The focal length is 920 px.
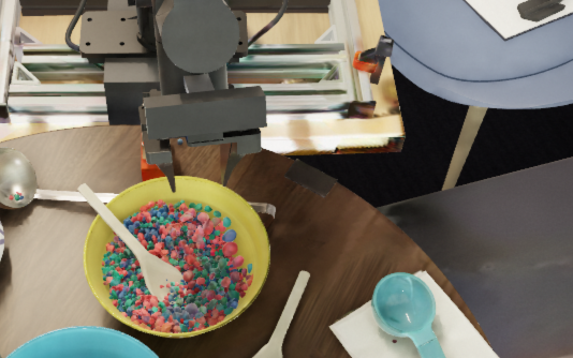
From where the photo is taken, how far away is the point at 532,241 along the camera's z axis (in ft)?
5.858

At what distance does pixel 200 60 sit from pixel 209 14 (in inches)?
1.36

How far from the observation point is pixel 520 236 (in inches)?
70.55

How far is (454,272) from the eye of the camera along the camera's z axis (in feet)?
5.686

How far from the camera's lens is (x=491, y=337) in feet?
5.435

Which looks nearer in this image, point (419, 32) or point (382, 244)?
point (382, 244)

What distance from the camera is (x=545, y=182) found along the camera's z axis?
1883 mm

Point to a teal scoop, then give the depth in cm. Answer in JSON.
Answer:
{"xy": [410, 303], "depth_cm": 90.8}

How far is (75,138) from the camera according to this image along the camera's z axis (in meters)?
1.012

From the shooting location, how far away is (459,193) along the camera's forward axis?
6.076ft

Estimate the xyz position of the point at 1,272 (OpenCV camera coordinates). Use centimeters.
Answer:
(-28.6, 9.4, 90.8)

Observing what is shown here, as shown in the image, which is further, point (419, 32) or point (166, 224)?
point (419, 32)

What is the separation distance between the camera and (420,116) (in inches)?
96.73

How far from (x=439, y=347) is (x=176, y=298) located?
254mm

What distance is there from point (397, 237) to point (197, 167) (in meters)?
0.227

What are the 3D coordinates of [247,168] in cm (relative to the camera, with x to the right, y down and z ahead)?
(-4.3, -1.1, 100.6)

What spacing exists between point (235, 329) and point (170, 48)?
33.2 centimetres
